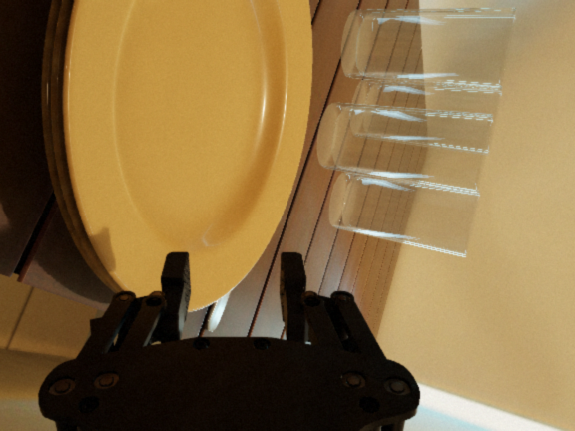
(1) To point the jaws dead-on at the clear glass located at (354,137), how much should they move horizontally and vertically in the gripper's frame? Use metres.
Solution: 0.107 metres to the right, 0.033 metres down
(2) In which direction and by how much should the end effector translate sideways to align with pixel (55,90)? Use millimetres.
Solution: 61 millimetres to the left
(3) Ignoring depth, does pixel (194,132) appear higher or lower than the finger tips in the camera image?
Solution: higher
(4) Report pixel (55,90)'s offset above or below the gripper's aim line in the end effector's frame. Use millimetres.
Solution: 67 millimetres up
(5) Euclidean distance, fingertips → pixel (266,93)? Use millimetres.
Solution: 183 millimetres
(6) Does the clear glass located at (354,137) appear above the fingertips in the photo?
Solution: yes
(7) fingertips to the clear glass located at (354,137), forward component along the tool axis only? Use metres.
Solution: 0.299 metres
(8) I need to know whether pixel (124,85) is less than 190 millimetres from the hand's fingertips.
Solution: yes
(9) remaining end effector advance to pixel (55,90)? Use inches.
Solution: 0.6 inches
